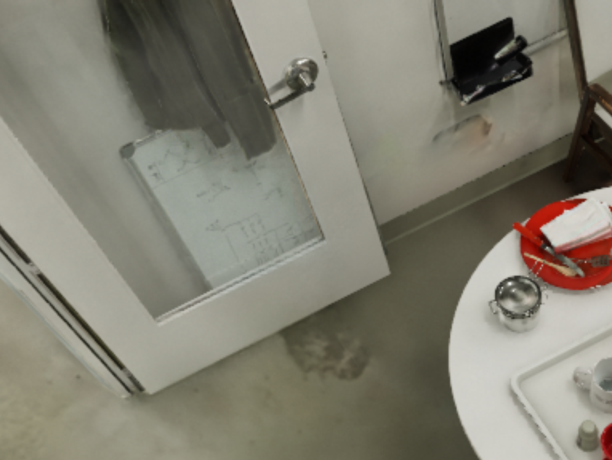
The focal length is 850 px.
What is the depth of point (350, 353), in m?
2.81
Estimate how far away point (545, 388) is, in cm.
178.8
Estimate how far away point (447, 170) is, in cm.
287.9
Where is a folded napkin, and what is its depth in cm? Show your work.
Position in the image: (561, 233)
Edge pixels: (551, 245), (610, 211)
Apparent span = √((610 − 551)² + (245 − 211)²) = 68 px
Actual span ≈ 16.4 cm
Distance = focal length × actual span ÷ apparent span = 850 × 16.4 ÷ 68 = 205.0 cm
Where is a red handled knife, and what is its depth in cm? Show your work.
Position in the image: (540, 244)
Edge pixels: (512, 223), (584, 274)
Apparent span = √((584 − 512)² + (274 − 223)²) = 88 px
Actual span ≈ 20.7 cm
Distance = focal length × actual span ÷ apparent span = 850 × 20.7 ÷ 88 = 199.9 cm
